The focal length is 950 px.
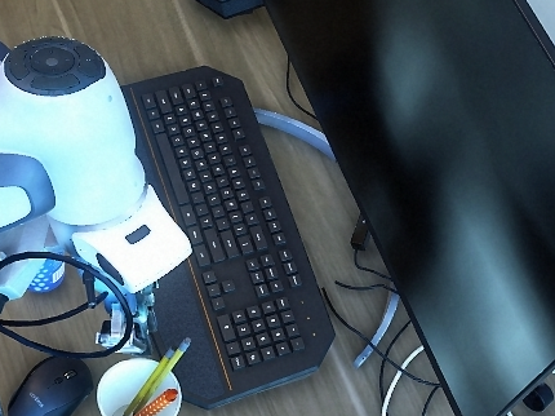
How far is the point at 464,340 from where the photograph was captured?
1019 mm

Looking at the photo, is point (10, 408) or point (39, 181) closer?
point (39, 181)

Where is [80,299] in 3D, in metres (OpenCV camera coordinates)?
(-0.243, 0.112, 1.171)

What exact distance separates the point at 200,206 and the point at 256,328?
0.183 metres

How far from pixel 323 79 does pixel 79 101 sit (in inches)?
23.49

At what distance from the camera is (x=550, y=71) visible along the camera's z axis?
2.646 feet

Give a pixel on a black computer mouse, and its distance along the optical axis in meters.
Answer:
(62,380), 1.070 meters

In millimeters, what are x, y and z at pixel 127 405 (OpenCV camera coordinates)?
(-175, 229, 1095)

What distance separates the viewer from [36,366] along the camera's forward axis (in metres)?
1.074

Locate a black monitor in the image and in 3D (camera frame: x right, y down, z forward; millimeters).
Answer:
(505, 228), at (217, 19, 909)

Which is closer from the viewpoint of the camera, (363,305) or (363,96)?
(363,96)

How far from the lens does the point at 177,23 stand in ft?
4.752

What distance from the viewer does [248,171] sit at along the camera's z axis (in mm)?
1254

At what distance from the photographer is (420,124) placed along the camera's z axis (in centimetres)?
102.4

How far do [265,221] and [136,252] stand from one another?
1.556 feet

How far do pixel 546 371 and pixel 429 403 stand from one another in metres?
0.309

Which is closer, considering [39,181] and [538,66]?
[39,181]

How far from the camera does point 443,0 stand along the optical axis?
93.9 cm

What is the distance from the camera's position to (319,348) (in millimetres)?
1141

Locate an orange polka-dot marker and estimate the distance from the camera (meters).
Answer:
(165, 398), 1.006 meters
